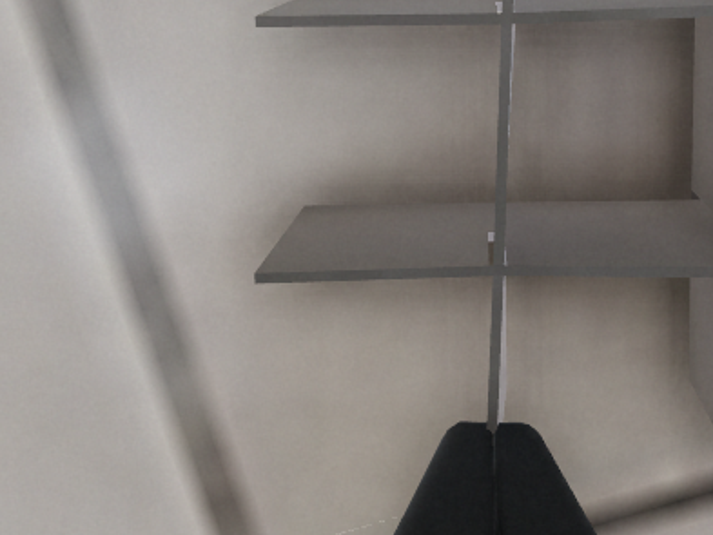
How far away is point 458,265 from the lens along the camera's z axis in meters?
0.10

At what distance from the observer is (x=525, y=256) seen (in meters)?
0.10

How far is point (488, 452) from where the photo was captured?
9.8 cm

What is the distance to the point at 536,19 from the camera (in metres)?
0.10

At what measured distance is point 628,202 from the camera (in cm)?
12.6

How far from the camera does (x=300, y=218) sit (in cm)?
12.3

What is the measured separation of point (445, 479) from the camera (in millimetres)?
93

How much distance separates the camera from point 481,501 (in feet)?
0.29
